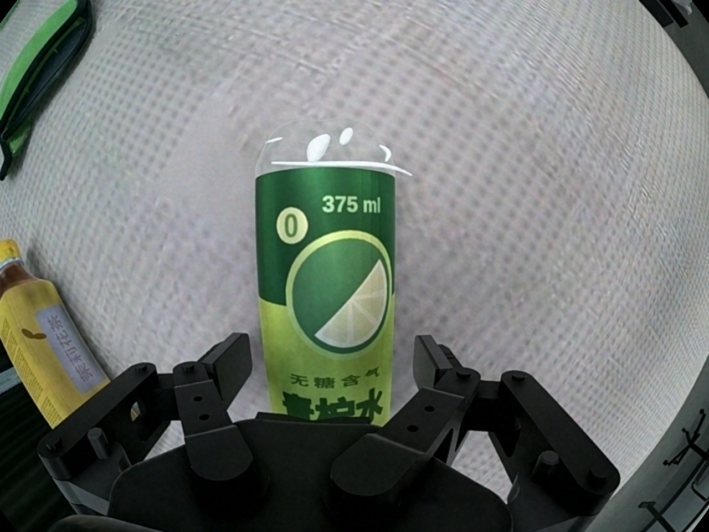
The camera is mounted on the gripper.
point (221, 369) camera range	10.1 cm
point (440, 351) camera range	11.1 cm
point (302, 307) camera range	10.0 cm
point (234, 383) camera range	11.2 cm
